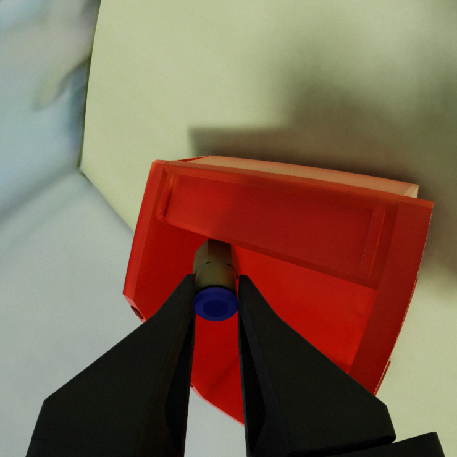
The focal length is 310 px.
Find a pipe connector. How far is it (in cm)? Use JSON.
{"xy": [217, 296], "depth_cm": 9.9}
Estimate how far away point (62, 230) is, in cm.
25.3
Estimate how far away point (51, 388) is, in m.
0.199
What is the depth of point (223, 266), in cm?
11.0
